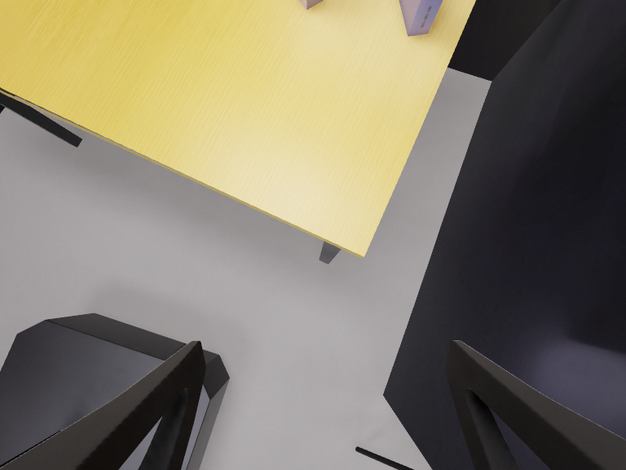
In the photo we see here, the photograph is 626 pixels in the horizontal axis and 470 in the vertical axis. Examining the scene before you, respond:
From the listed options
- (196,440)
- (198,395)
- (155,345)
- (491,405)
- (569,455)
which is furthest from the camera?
(155,345)

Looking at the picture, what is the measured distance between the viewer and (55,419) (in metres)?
0.865

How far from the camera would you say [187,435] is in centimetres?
9.5

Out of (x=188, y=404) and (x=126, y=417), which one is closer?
(x=126, y=417)

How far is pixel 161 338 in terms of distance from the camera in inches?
42.20

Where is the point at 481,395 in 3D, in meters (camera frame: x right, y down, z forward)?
(0.048, 0.045, 0.087)

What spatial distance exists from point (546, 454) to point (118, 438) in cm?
8.9

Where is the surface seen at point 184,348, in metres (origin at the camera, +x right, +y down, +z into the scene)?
(-0.041, 0.036, 0.099)

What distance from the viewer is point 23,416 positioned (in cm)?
86.6

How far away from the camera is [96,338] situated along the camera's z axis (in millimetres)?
899

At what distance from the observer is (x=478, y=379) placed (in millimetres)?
88

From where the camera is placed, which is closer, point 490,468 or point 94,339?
point 490,468

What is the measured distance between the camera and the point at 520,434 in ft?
0.236

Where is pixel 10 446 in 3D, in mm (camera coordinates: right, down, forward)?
(-842, 588, 854)

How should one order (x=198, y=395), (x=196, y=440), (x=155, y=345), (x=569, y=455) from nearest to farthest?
(x=569, y=455) → (x=198, y=395) → (x=196, y=440) → (x=155, y=345)

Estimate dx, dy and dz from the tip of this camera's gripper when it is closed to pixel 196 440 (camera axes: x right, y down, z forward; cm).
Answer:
(-32.9, 53.1, 75.0)

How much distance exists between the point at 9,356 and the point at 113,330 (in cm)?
25.9

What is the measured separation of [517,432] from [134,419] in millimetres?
89

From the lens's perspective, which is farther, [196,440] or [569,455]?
[196,440]

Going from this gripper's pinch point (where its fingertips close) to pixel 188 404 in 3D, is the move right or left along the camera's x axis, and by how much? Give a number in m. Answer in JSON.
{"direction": "left", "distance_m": 0.043}

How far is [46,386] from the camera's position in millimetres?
878

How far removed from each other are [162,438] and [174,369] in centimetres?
2.2

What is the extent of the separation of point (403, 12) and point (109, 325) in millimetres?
1184

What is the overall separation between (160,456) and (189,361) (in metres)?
0.025

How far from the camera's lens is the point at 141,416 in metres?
0.071

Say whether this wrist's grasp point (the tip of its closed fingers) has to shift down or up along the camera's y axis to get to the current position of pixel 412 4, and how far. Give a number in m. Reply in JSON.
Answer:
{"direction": "up", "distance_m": 0.380}

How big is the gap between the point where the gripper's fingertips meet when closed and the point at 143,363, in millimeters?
980
